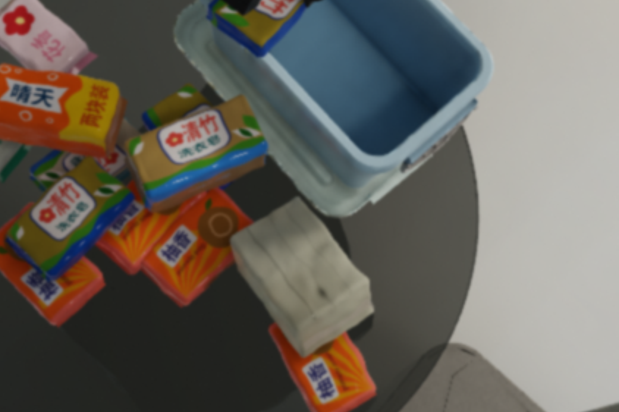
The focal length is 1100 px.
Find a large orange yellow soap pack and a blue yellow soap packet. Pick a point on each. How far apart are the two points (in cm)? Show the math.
Large orange yellow soap pack: at (34, 100), depth: about 107.1 cm
Blue yellow soap packet: at (85, 222), depth: about 106.7 cm
Gap in the image plane: about 12.9 cm
Depth gap = 107.1 - 106.7 = 0.4 cm
Straight-line distance = sqrt(gap in the image plane^2 + depth gap^2) = sqrt(12.9^2 + 0.4^2) = 12.9 cm
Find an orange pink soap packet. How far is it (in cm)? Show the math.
Pixel: (194, 241)
Edge pixels: (159, 287), (238, 207)
Size in pixels = sqrt((238 - 159)^2 + (287 - 207)^2) = 112 px
Real size: about 11.1 cm
Distance = focal length * real size / size in pixels = 1100 * 11.1 / 112 = 109.0 cm
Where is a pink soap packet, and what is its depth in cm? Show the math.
Pixel: (46, 30)
Edge pixels: (20, 62), (59, 19)
Size in pixels = sqrt((59 - 20)^2 + (62 - 19)^2) = 58 px
Real size: about 6.1 cm
Distance = focal length * real size / size in pixels = 1100 * 6.1 / 58 = 115.7 cm
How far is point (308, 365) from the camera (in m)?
1.082
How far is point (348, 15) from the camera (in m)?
1.249
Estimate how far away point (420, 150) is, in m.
1.055
